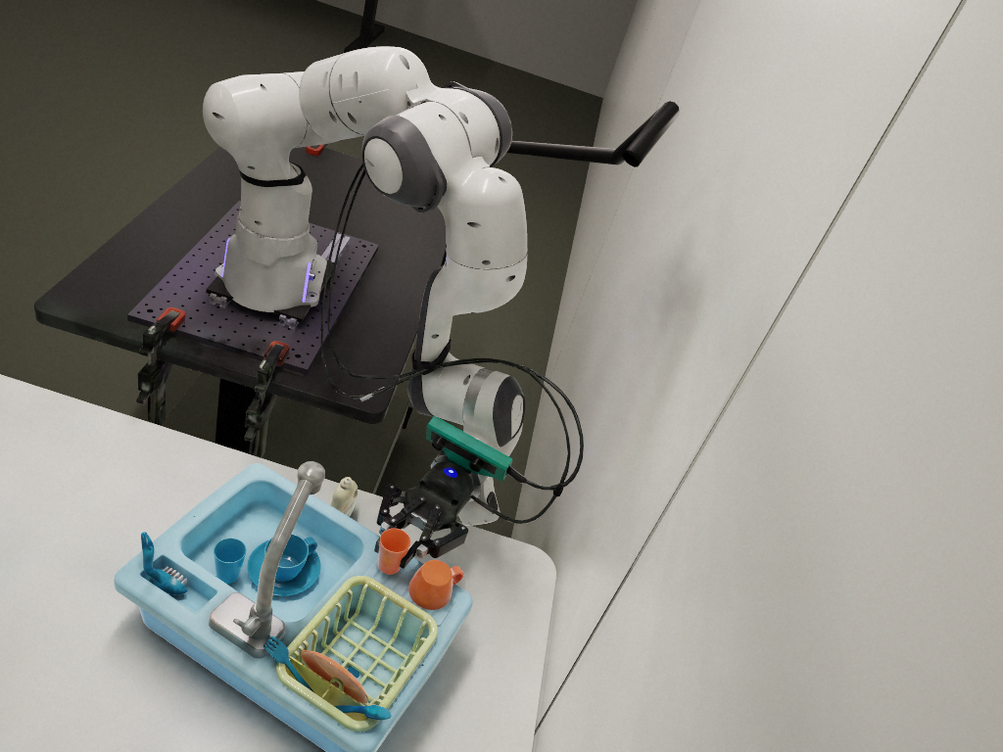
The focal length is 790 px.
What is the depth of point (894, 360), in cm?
45.0
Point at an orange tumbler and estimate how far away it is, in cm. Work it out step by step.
Location: (393, 551)
Opposite edges: (382, 572), (399, 529)
Apparent size = √((399 - 382)² + (572 - 529)²) = 46 px
Physical size ≈ 6.1 cm
Depth = focal length · physical size / apparent size = 790 · 6.1 / 46 = 104.8 cm
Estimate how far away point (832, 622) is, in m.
0.43
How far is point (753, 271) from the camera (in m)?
0.77
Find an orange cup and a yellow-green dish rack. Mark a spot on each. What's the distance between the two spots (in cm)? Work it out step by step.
Orange cup: at (430, 585), depth ≈ 103.2 cm
Yellow-green dish rack: at (330, 694), depth ≈ 94.4 cm
Offset in the image plane ≈ 15.4 cm
Depth offset = 103.2 - 94.4 = 8.8 cm
Total distance = √(offset in the image plane² + depth offset²) = √(15.4² + 8.8²) = 17.7 cm
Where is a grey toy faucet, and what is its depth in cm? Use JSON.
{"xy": [249, 631], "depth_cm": 90.9}
